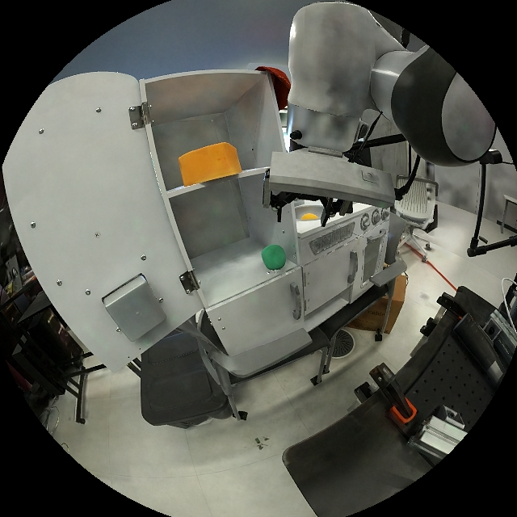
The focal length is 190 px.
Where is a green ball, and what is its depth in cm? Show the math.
Location: (273, 254)
Edge pixels: (268, 245), (280, 268)
Apparent size = sqrt((280 - 268)^2 + (268 - 245)^2) = 26 px
Actual size: about 6.3 cm
Distance from the camera = focal length * actual size / apparent size = 190 * 6.3 / 26 = 46.0 cm
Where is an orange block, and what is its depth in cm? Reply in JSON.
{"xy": [198, 160], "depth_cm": 27.4}
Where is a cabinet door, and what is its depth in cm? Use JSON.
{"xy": [329, 270], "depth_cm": 52.5}
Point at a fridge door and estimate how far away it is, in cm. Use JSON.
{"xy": [104, 185], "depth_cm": 19.7}
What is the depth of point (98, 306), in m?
0.218
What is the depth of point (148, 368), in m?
0.753
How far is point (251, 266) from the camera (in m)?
0.505
